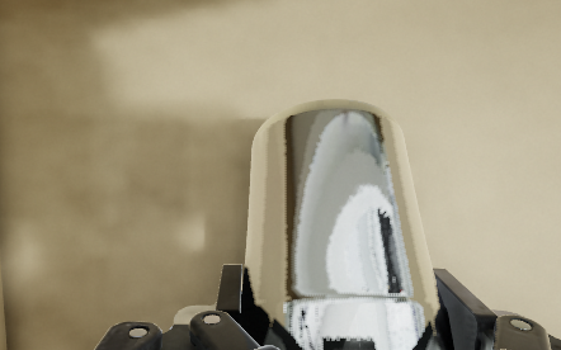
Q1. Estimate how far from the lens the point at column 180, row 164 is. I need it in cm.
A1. 20.2 cm.

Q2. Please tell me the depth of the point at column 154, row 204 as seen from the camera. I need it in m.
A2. 0.193 m.

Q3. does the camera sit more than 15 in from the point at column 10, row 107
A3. No.

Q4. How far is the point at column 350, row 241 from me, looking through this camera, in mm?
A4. 126 mm.

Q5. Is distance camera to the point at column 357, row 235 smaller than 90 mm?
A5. No.

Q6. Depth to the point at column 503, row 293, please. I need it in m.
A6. 0.190 m.

